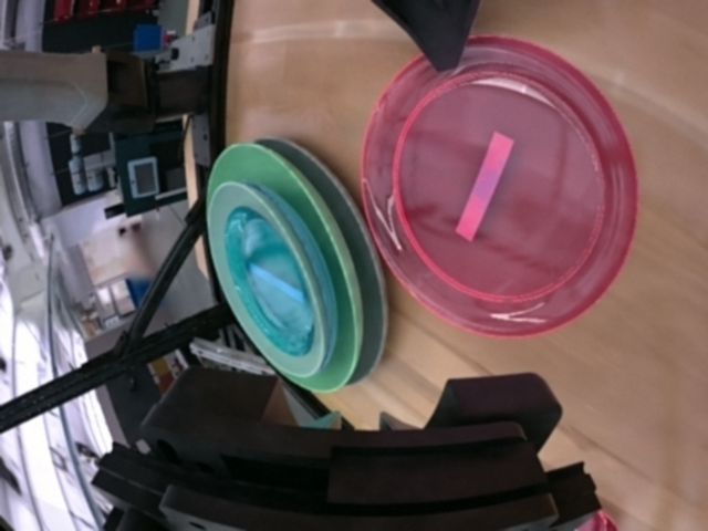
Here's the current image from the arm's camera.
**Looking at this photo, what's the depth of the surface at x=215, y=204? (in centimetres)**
28.8

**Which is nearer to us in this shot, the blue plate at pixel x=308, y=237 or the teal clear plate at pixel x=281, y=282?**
blue plate

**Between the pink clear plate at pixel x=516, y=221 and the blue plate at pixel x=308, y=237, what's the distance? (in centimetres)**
13.8

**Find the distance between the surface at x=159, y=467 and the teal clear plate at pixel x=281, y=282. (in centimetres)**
25.0

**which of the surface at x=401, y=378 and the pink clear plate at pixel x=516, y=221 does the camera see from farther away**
surface at x=401, y=378

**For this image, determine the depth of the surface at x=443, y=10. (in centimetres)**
9.5

